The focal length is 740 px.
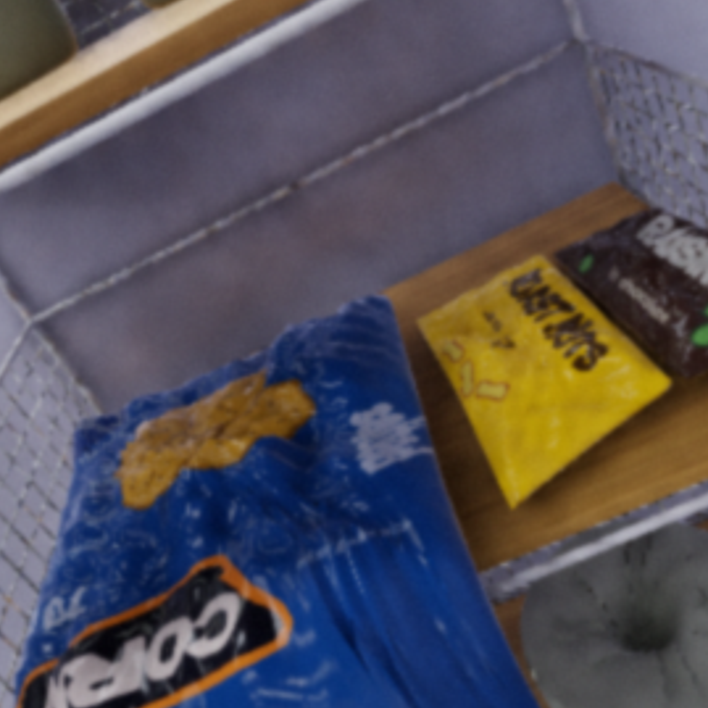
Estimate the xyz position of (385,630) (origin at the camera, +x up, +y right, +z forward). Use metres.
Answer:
(-0.066, 0.008, 0.182)

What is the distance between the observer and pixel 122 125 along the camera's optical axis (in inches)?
5.65

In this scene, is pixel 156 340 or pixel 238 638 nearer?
pixel 238 638

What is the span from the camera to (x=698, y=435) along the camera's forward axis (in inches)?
8.68

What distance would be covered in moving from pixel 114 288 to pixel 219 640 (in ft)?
0.750

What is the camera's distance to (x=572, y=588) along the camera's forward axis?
0.345 m

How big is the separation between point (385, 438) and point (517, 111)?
212 mm

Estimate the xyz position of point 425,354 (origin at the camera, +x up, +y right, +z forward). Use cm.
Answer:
(0.0, 3.0, 31.8)

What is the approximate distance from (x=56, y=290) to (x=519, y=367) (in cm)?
24.4

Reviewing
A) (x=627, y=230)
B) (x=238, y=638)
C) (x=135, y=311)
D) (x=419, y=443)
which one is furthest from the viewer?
(x=135, y=311)

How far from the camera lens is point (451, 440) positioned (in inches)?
10.53

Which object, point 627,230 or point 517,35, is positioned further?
point 517,35

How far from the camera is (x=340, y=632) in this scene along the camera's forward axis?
181mm

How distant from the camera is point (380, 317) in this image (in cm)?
29.8

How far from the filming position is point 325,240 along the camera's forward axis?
0.387 m

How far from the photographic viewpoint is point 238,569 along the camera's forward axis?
21.1cm

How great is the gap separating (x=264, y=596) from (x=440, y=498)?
56 mm
